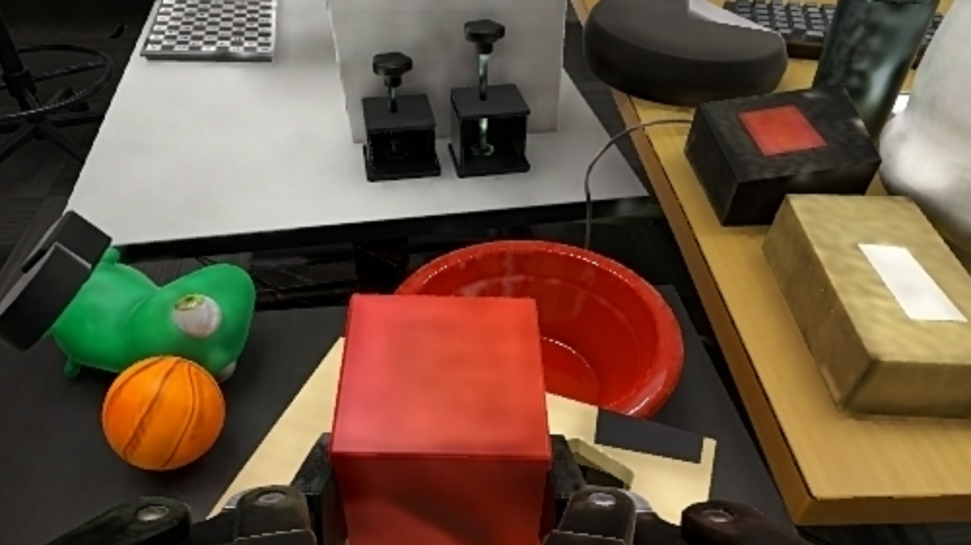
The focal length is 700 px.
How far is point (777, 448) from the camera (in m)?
0.388
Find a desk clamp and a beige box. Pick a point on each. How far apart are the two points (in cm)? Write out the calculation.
Desk clamp: at (484, 113), depth ≈ 77.2 cm
Beige box: at (861, 278), depth ≈ 41.9 cm
Offset across the image ≈ 30.5 cm
Depth offset = 77.2 - 41.9 = 35.3 cm
Straight-line distance = √(offset across the image² + depth offset²) = √(30.5² + 35.3²) = 46.7 cm
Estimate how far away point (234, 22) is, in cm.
114.8
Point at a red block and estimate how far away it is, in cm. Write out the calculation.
Pixel: (443, 489)
Edge pixels: (330, 435), (549, 435)
Size in the image = 549 - 330 = 219 px
Actual size ≈ 4.5 cm
Depth = focal length × actual size / size in the image = 700 × 4.5 / 219 = 14.4 cm
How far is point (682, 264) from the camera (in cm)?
173.7
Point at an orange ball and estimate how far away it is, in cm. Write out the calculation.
Pixel: (144, 416)
Edge pixels: (164, 356), (164, 468)
Size in the image = 468 - 356 = 112 px
Actual size ≈ 6.0 cm
Depth = focal length × actual size / size in the image = 700 × 6.0 / 112 = 37.5 cm
